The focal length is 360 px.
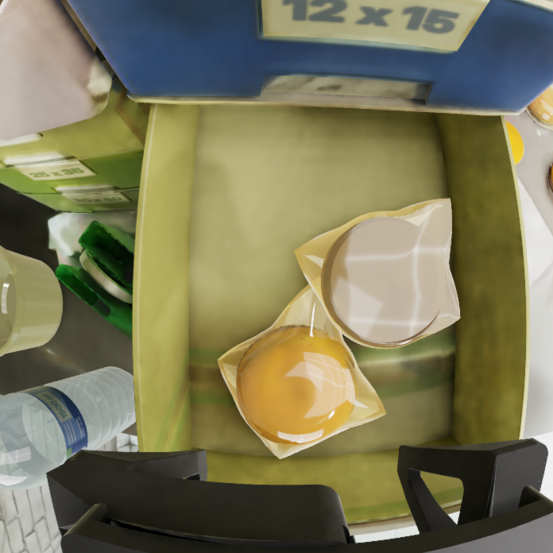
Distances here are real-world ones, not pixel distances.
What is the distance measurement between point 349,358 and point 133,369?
5.22 inches

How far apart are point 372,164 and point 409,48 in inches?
5.56

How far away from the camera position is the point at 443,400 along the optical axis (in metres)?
0.25

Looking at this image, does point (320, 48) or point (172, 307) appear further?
point (172, 307)

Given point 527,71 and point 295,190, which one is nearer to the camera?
point 527,71

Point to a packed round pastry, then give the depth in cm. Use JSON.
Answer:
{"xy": [279, 387], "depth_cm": 21.5}

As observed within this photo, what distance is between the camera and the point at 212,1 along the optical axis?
102 mm

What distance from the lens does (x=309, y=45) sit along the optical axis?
0.418 ft

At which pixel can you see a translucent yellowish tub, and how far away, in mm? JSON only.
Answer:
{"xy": [13, 295], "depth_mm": 472}

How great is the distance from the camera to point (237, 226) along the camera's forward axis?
0.856 feet

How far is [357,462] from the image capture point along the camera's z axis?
233mm

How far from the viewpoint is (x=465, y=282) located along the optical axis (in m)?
0.24

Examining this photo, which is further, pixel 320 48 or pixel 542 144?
pixel 542 144

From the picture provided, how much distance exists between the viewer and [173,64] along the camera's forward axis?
14.3 cm

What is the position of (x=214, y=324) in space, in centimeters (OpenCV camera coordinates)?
(-4.5, 3.5, 25.6)

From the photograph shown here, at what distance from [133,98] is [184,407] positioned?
20.6 centimetres

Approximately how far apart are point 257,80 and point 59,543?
1240 mm

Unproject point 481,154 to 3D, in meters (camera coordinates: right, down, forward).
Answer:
(0.140, -0.081, 0.206)

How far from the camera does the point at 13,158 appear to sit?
25.9cm
